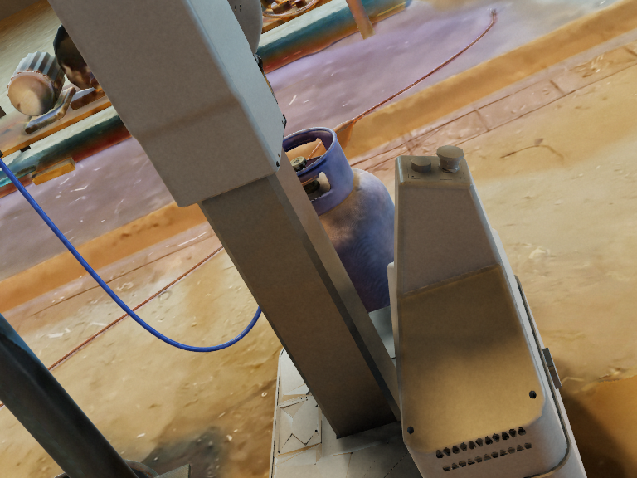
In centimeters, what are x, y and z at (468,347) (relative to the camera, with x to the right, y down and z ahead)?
(21.8, 15.8, 120.6)

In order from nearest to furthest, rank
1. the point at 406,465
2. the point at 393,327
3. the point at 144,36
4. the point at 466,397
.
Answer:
the point at 144,36
the point at 466,397
the point at 406,465
the point at 393,327

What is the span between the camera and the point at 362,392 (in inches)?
53.52

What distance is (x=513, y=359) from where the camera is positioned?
117.8cm

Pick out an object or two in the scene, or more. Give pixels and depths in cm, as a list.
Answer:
- reddish-brown cord (343, 126): 275.6 cm
- blue gas hose (60, 237): 169.6 cm

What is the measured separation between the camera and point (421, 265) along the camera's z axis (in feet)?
4.06

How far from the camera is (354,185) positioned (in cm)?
178.8

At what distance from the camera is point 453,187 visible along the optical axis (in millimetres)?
1163

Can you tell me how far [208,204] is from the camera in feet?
3.82

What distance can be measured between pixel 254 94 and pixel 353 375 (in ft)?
1.62

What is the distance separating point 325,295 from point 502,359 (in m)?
0.28

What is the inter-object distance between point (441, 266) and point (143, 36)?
54.4 cm

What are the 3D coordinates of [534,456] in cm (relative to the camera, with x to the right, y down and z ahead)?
(30.7, 30.9, 117.4)

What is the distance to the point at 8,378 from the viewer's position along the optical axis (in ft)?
4.11

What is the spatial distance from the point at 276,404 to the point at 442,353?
449mm

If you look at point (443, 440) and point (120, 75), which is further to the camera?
point (443, 440)

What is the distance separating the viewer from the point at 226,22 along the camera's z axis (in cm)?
110.7

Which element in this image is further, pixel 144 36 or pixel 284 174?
pixel 284 174
